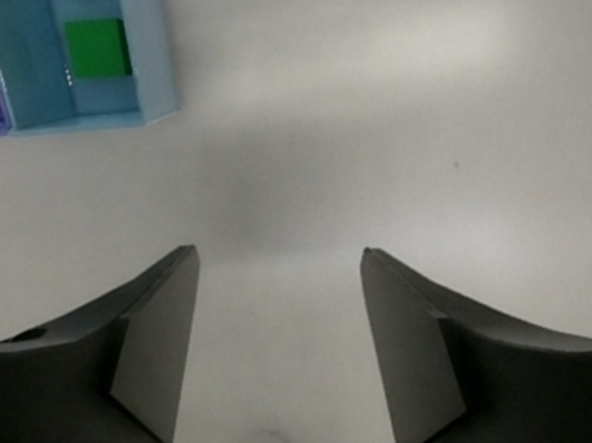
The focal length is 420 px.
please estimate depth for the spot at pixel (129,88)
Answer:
about 28 centimetres
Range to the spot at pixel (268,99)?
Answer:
about 29 centimetres
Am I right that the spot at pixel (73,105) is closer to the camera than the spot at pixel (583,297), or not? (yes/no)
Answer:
yes
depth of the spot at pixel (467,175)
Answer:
about 31 centimetres
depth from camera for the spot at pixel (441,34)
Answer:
about 27 centimetres
